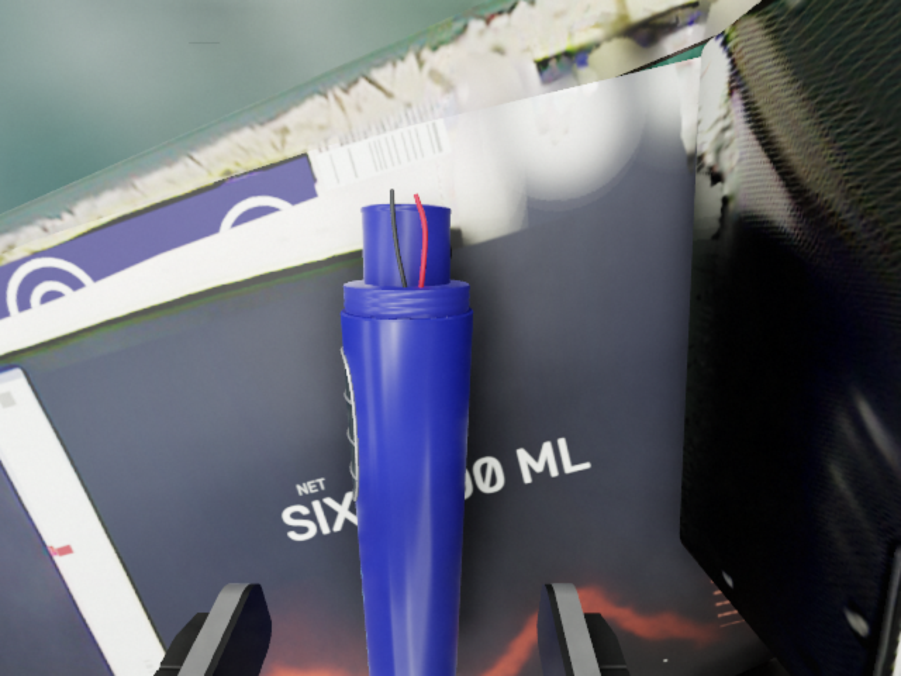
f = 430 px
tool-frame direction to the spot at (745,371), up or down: up
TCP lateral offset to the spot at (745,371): 97 mm to the right
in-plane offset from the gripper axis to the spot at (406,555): 2 mm to the left, 11 mm down
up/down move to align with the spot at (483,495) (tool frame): 23 mm down
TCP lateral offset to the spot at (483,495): 24 mm to the right
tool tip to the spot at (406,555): 25 mm
